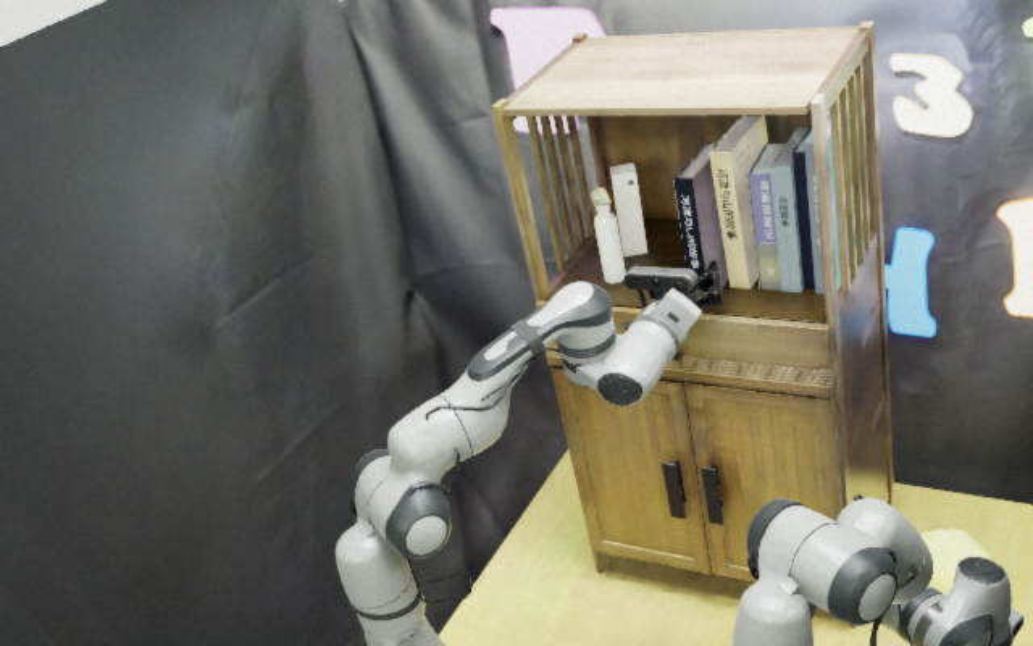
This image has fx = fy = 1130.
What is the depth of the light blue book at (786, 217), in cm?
196.8
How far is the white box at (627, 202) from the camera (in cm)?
223.5
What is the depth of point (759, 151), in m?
2.005
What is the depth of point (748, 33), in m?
2.030
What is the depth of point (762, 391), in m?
2.010
